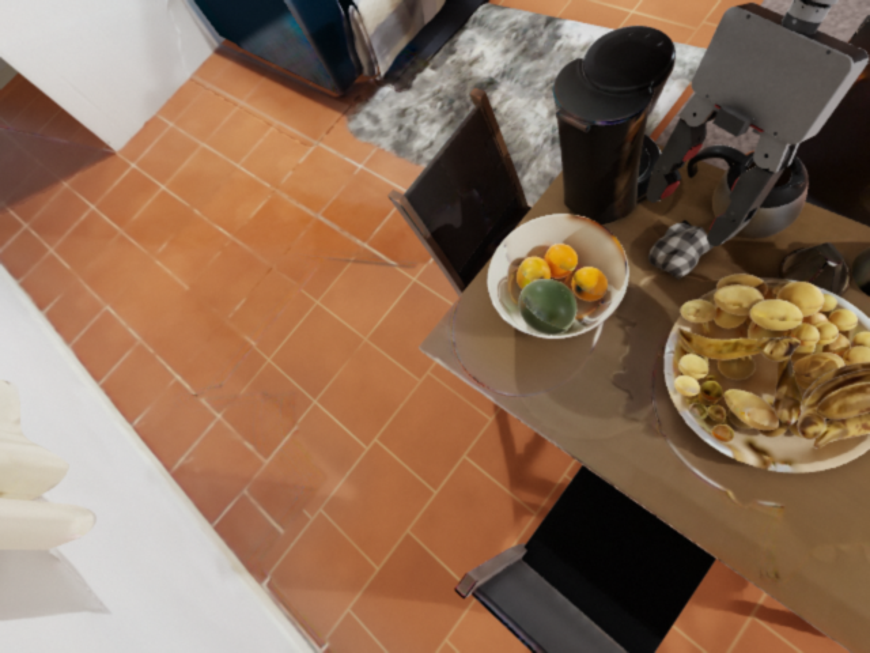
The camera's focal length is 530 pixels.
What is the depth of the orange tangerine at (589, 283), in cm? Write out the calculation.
Actual size ≈ 6.1 cm
Endpoints: (572, 283), (607, 283)
Apparent size = 607 - 572 = 35 px
Depth = focal length × actual size / apparent size = 530 × 6.1 / 35 = 92.4 cm
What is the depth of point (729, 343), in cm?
82.4
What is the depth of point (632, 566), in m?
1.06
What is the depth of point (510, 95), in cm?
217.0
